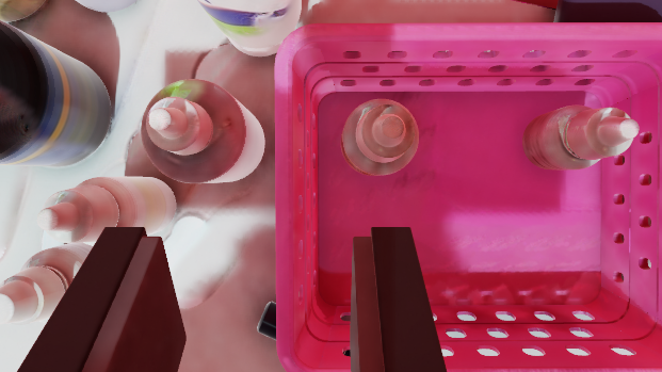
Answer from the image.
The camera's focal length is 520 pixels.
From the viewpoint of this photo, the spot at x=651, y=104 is 20.6 cm away.
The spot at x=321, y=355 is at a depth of 19.2 cm.
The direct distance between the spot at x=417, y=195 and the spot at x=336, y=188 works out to 3.7 cm.
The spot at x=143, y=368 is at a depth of 7.8 cm.
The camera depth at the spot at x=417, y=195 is 23.7 cm.
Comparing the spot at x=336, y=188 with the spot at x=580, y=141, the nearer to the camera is the spot at x=580, y=141.
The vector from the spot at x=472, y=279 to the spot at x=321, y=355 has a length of 8.4 cm.
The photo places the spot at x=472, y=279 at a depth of 23.8 cm.
